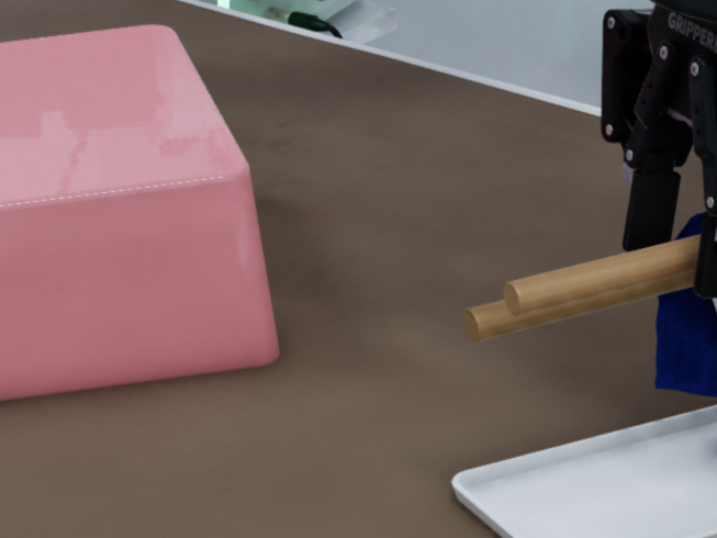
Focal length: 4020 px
(1) How far does the camera sit from pixel (439, 19), in m? Just the number.
Solution: 3.15
(2) Distance of pixel (65, 160) relative to pixel (244, 280), in m? Just the number.
Solution: 0.11
(3) Any idea how far pixel (390, 44) is from pixel (439, 19), in m? Just the number.
Solution: 0.06
